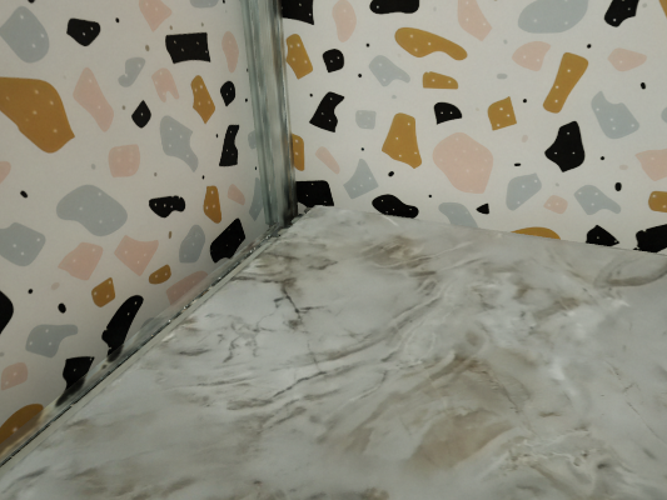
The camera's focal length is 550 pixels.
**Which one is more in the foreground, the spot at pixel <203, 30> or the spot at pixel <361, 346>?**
the spot at pixel <361, 346>

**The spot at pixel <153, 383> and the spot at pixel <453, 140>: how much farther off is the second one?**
approximately 17.5cm

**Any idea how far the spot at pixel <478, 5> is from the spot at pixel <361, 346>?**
approximately 30.6cm

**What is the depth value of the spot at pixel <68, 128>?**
approximately 38.3cm

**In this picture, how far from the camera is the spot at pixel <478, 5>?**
approximately 46.6cm

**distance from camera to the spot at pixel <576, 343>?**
approximately 36.8cm

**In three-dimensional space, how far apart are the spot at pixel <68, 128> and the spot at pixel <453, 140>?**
approximately 33.2cm

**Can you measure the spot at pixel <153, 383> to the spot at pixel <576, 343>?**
approximately 27.8cm

